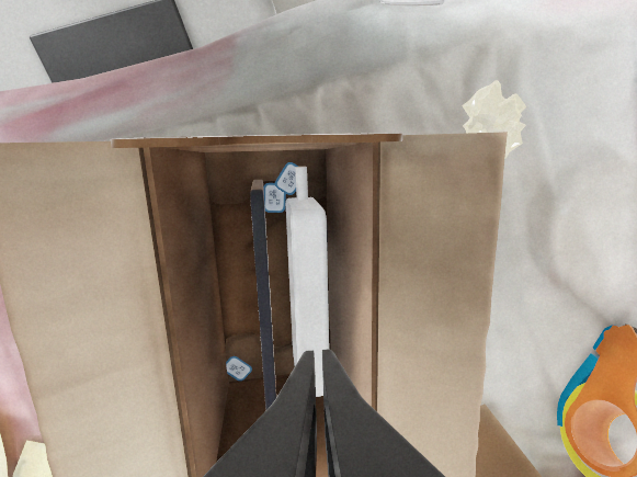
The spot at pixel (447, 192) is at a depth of 0.148 metres.
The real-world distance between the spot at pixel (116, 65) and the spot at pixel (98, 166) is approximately 0.466 metres.
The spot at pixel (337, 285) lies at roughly 0.270 metres from the camera.
